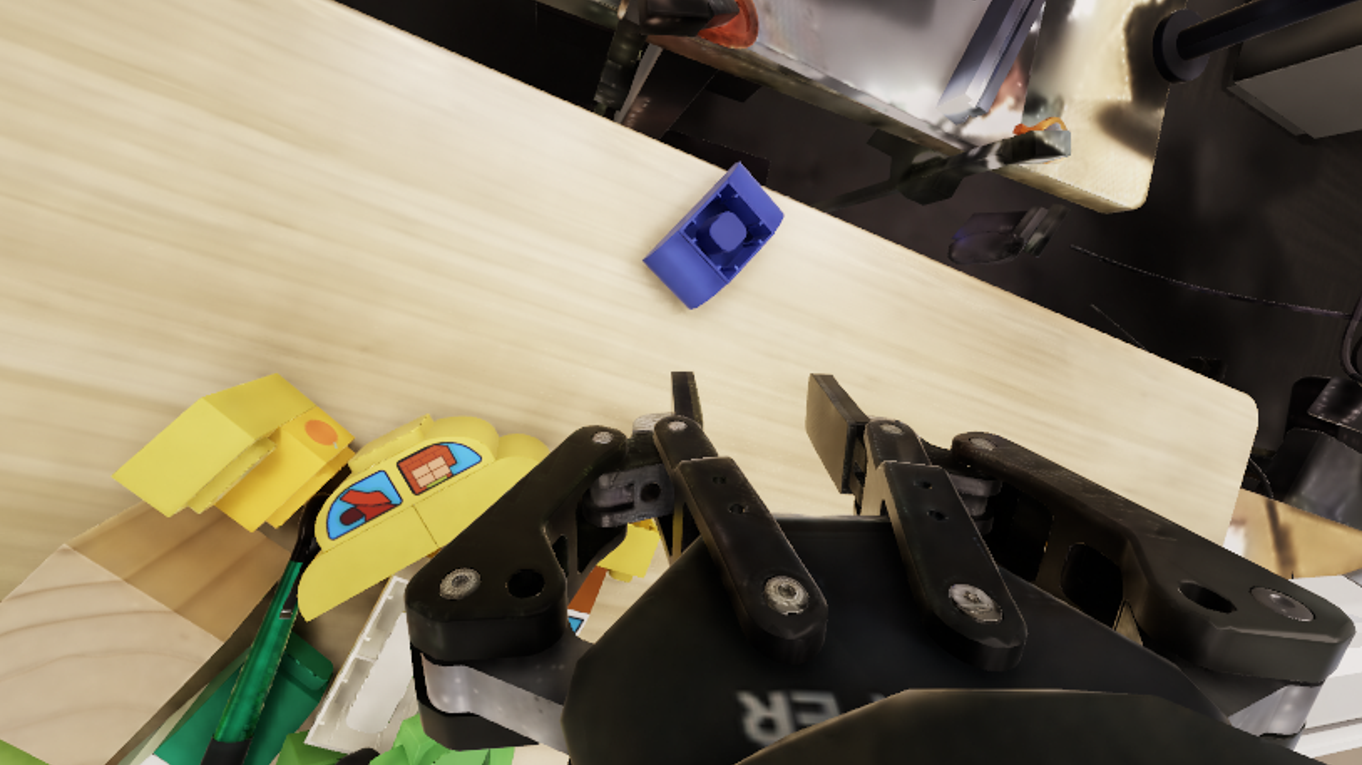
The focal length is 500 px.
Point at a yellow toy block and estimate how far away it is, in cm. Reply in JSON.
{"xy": [263, 437], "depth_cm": 16.0}
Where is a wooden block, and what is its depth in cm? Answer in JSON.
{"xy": [76, 710], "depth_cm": 14.2}
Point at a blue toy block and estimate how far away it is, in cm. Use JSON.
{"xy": [706, 231], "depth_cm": 21.4}
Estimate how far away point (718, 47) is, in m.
0.33
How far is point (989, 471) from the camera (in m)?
0.11
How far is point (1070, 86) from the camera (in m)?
0.41
